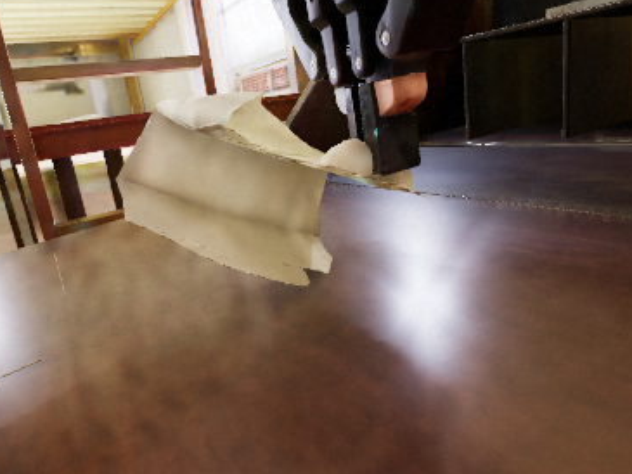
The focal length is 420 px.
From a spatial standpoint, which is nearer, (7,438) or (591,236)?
(7,438)

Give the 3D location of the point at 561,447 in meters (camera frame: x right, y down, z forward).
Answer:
(0.059, 0.052, 0.115)

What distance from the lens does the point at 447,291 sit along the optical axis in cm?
19.6

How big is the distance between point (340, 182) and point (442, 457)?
34.5cm

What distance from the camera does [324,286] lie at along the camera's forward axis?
218 mm

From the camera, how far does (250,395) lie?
14.7 centimetres

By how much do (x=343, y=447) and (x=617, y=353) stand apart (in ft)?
0.30

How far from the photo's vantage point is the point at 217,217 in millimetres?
222

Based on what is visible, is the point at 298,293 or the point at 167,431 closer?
the point at 167,431

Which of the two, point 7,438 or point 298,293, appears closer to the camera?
point 7,438

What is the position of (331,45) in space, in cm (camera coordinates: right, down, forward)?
(0.5, -8.0, 17.2)

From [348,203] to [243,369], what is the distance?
8.64 inches

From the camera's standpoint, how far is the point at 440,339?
0.534 feet

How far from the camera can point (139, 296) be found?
240 millimetres

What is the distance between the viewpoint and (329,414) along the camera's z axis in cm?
13.5

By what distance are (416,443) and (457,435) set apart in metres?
0.01

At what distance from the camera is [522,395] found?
133mm
